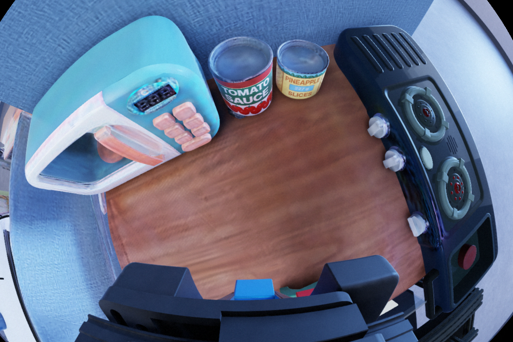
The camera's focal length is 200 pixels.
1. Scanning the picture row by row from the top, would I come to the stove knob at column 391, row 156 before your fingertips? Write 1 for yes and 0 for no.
1.
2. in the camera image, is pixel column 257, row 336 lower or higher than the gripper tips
In the camera image, pixel column 257, row 336 appears lower than the gripper tips.
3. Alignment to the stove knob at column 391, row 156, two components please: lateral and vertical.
Shift it 17.8 centimetres to the right and 9.2 centimetres up.
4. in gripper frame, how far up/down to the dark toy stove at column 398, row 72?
The up/down offset of the dark toy stove at column 398, row 72 from the tool axis, in the gripper frame, is 21.1 centimetres up.
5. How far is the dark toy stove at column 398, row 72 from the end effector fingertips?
Close to 32.8 centimetres.
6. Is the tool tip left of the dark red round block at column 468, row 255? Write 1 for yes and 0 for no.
1
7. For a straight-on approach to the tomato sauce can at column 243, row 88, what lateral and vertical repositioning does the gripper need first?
Approximately 0.8 centimetres to the left and 15.9 centimetres up.
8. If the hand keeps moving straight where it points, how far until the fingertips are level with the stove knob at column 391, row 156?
Close to 10.5 centimetres.
